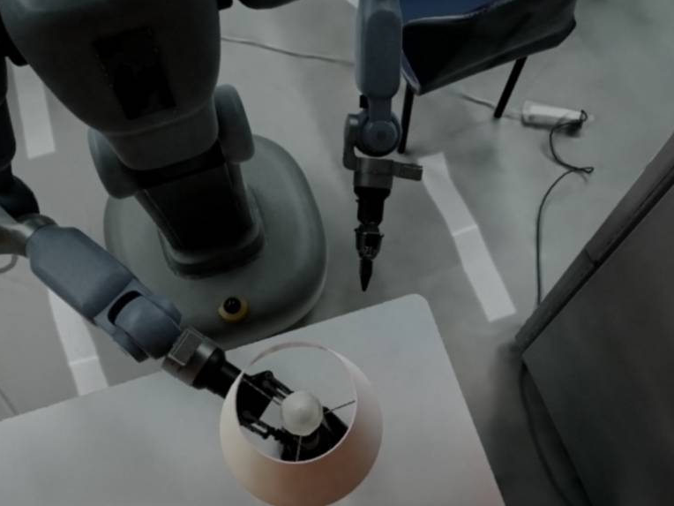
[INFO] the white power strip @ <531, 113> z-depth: 2.29 m
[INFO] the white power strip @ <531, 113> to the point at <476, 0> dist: 0.44 m
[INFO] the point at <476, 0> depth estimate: 2.00 m
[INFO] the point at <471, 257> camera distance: 2.16 m
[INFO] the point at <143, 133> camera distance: 1.10 m
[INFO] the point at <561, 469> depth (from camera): 1.94 m
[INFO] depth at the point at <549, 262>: 2.15 m
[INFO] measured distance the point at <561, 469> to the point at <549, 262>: 0.57 m
